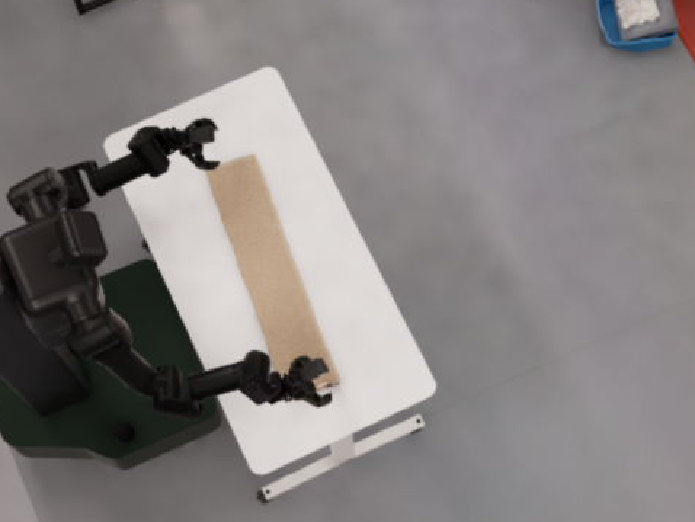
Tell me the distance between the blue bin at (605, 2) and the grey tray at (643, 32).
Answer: 0.20 meters
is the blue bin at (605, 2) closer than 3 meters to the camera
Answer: no
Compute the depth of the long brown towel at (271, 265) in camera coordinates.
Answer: 4.47 meters
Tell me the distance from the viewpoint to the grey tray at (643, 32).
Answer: 5.50 meters
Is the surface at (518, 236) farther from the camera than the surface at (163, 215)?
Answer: yes
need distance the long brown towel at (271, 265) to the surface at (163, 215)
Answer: 0.38 meters
